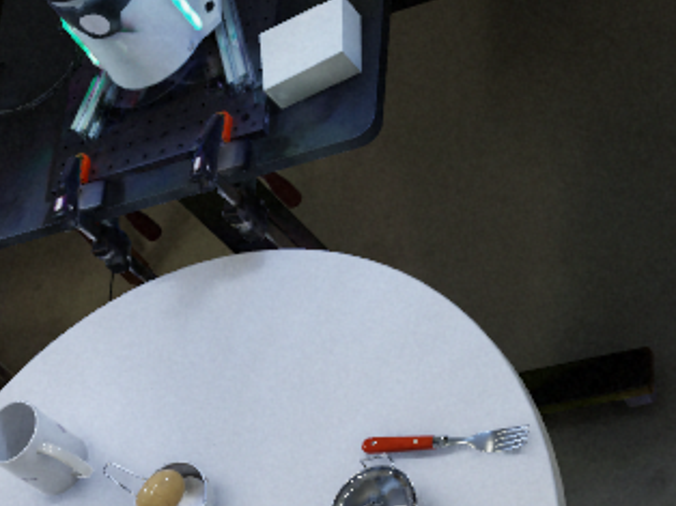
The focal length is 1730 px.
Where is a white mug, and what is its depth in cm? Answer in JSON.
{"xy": [22, 455], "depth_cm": 197.6}
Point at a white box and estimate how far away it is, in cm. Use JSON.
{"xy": [336, 52], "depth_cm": 190.3}
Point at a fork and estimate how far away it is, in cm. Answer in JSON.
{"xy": [481, 440], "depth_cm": 177.3}
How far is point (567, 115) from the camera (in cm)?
287.1
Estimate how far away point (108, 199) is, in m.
2.06
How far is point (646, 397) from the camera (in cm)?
252.8
